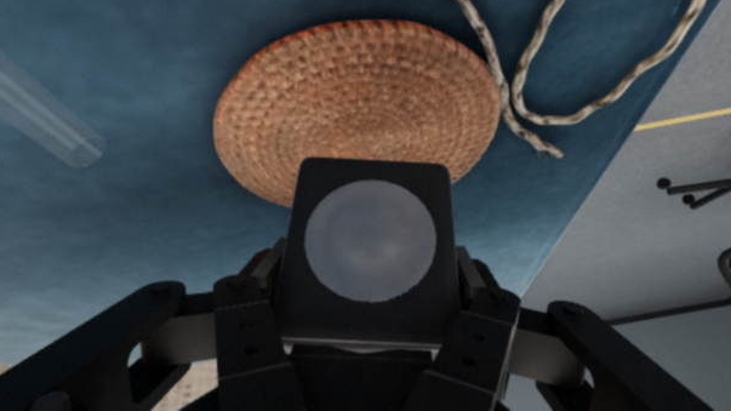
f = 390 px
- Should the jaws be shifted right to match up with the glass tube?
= no
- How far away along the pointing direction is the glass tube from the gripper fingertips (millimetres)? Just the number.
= 30
